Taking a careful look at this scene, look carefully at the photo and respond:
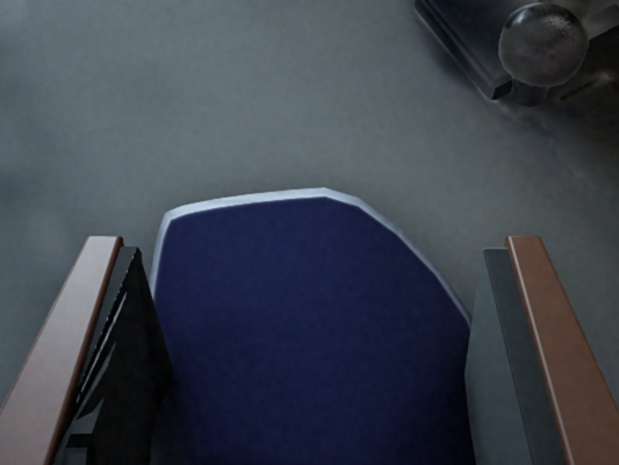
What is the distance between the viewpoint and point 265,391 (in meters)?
0.104

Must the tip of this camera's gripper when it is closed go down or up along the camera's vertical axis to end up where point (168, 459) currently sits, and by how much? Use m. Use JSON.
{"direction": "down", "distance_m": 0.018}

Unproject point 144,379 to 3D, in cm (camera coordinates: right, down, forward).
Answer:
(-2.1, 1.9, 10.6)

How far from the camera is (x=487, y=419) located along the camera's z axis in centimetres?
9.9

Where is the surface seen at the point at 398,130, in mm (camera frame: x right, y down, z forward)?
(18, -20, 165)

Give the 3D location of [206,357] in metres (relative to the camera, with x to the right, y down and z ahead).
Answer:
(-0.014, 0.017, 0.113)

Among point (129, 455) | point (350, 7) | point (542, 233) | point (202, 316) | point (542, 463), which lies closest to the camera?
point (542, 463)

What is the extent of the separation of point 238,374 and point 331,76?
0.082 m

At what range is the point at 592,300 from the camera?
14.9 cm

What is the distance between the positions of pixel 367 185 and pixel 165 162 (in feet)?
0.130

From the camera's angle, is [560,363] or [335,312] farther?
[335,312]

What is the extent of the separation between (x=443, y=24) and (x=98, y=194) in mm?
77

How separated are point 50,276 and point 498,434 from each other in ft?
0.304

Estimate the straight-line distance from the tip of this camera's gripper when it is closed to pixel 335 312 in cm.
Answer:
0.4

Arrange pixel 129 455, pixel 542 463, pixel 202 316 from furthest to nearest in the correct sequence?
pixel 202 316 → pixel 129 455 → pixel 542 463

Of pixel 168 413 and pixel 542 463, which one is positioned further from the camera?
pixel 168 413

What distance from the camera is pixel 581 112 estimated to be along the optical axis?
0.166 m

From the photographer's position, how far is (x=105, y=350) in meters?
0.089

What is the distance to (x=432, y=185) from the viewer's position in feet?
0.524

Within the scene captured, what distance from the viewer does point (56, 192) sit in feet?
0.528

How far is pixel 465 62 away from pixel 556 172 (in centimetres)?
2.9

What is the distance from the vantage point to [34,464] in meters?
0.077

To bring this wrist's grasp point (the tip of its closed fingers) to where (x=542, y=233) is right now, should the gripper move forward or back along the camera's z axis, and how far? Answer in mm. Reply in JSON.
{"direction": "forward", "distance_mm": 44}

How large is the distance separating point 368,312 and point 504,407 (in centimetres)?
2.9

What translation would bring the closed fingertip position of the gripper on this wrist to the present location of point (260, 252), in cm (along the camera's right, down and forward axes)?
(-0.8, -0.8, 1.4)

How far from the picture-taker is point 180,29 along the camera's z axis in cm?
17.8

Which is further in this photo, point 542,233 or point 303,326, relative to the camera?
point 542,233
